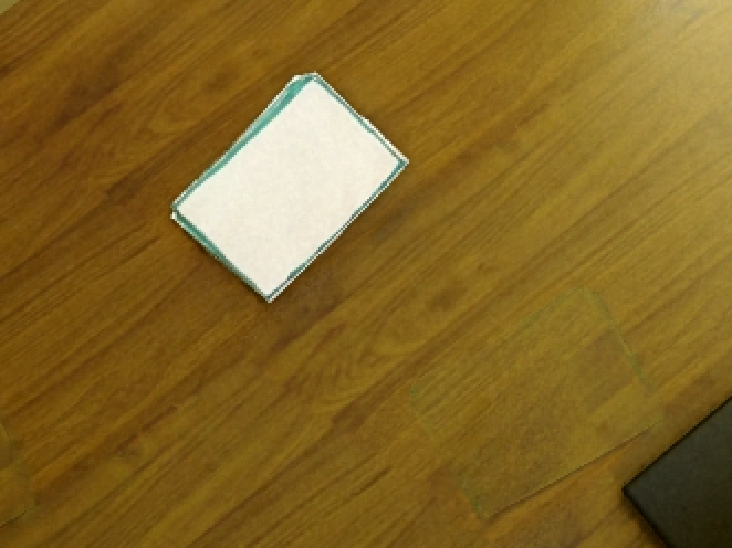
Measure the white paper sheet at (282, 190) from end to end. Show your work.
Physical size ≈ 15.1 cm
Endpoints: (216, 258), (358, 114)
Size in the image = √((358 - 216)² + (258 - 114)²) = 202 px
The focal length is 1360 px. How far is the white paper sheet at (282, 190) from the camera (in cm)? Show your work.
Distance = focal length · physical size / size in the image = 1360 · 15.1 / 202 = 101.7 cm
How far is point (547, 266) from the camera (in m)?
0.990
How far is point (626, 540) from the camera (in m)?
0.938
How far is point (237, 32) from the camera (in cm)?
103.7
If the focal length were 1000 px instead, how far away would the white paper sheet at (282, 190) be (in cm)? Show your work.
Distance = focal length · physical size / size in the image = 1000 · 15.1 / 202 = 74.8 cm
